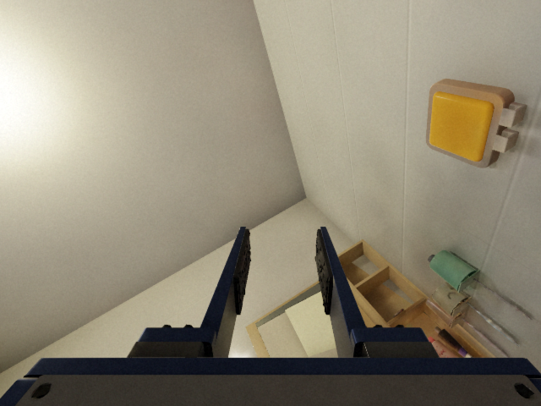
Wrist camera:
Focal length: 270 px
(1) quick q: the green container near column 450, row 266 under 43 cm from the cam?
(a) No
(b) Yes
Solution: a
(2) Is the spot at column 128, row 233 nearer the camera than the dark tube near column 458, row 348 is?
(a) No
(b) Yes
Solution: a
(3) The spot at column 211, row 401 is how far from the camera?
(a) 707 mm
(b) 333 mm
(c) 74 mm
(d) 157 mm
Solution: c
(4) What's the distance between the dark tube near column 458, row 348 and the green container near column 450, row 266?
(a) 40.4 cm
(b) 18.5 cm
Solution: a
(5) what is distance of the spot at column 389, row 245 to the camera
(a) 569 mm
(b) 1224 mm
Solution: b
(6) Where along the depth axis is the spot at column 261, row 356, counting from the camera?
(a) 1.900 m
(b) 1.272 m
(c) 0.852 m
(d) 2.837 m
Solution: b
